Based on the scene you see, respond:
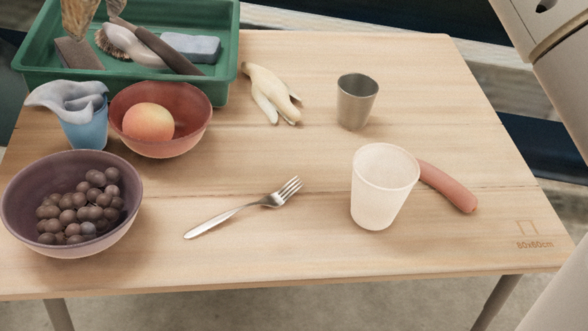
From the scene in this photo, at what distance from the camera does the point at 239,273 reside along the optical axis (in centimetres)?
68.7

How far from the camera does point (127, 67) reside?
97.0cm

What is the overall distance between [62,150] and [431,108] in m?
0.607

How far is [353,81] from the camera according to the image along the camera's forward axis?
90.9 cm

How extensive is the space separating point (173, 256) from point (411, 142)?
42.7 cm

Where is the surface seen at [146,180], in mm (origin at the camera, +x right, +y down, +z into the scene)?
(-209, 22, 784)

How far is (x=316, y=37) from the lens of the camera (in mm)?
1111

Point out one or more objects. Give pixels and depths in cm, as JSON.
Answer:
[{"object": "reddish curved cylinder", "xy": [467, 201], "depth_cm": 78.4}, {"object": "metal cup", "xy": [352, 91], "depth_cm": 92.0}, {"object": "scrubbing brush", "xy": [126, 44], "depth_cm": 95.2}, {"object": "white cup", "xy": [389, 170], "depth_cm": 76.4}, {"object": "silver fork", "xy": [194, 231], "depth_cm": 72.1}]

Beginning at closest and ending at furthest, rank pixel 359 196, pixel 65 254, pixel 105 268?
pixel 65 254, pixel 105 268, pixel 359 196

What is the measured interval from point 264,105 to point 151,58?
0.205 metres

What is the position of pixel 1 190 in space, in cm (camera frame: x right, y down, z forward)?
(-39.3, 3.4, 74.6)

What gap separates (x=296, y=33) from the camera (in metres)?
1.115

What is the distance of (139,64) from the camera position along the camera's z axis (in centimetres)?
94.0

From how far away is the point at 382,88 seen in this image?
3.291ft

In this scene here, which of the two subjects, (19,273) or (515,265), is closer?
(19,273)

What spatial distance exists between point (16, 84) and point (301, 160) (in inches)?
35.15

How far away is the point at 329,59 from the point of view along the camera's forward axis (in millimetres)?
1056

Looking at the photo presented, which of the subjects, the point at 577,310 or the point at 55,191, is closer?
the point at 577,310
